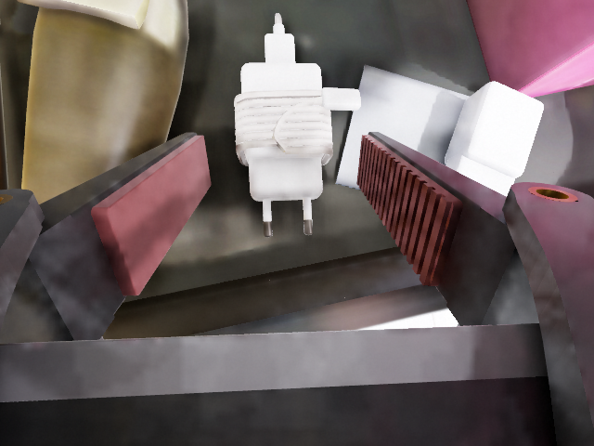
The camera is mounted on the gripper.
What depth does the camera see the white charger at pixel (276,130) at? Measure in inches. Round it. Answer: That's 5 in.
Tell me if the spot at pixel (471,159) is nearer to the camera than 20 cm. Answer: yes
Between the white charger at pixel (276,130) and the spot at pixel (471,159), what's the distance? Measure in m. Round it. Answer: The distance is about 0.09 m.
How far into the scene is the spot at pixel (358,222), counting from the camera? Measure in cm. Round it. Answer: Its depth is about 14 cm.
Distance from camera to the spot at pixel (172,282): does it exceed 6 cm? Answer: yes
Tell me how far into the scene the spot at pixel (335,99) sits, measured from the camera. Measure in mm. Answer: 118 mm.
